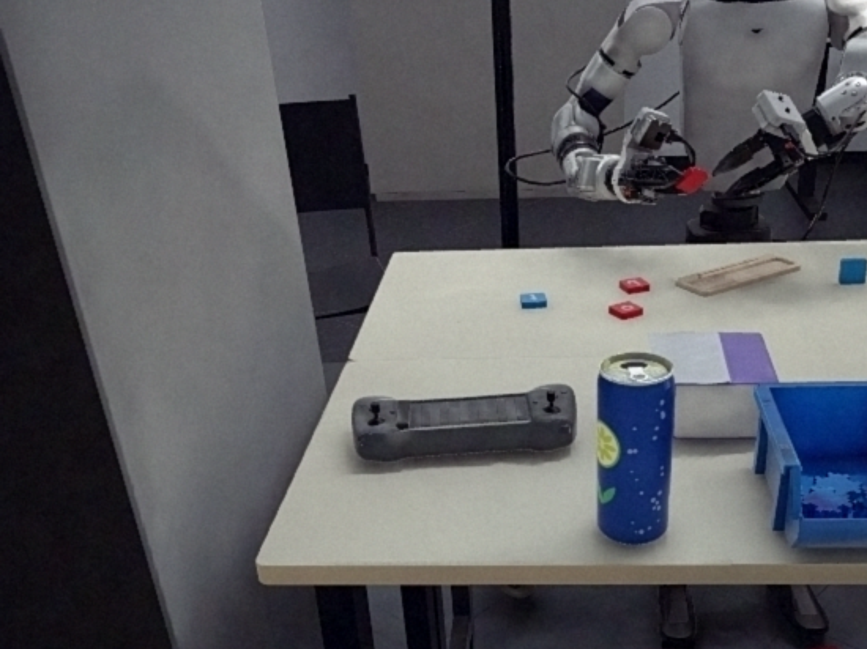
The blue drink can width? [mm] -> Best guess: 58 mm.
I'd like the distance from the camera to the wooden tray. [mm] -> 1314 mm, roughly.
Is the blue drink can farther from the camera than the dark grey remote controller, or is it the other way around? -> That would be the dark grey remote controller.
